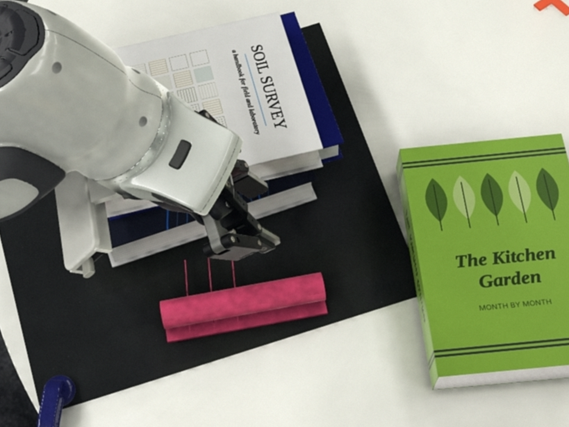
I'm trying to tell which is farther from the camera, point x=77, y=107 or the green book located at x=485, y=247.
green book located at x=485, y=247

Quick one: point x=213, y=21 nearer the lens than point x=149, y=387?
Nope.

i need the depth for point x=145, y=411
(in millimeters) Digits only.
945

